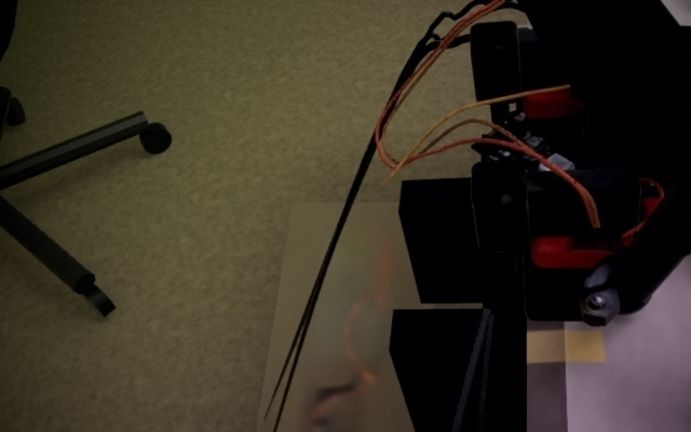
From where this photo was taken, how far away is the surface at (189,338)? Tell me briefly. It's about 1.3 meters away.
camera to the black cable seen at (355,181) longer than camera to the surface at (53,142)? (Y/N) N
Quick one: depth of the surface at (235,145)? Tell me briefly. Somewhere near 1.5 meters.
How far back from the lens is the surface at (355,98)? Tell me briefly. Looks like 1.6 meters.
